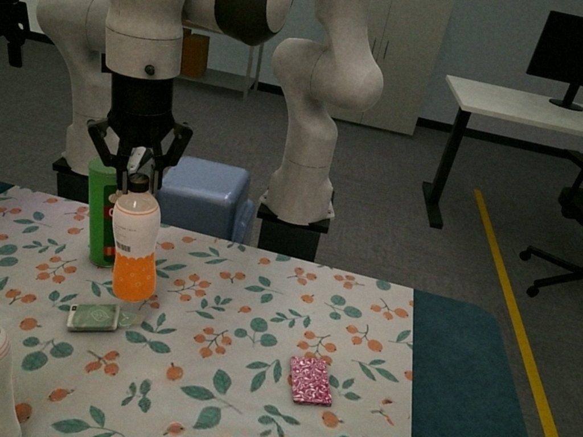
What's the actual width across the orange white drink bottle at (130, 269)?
About 2.2 inches.

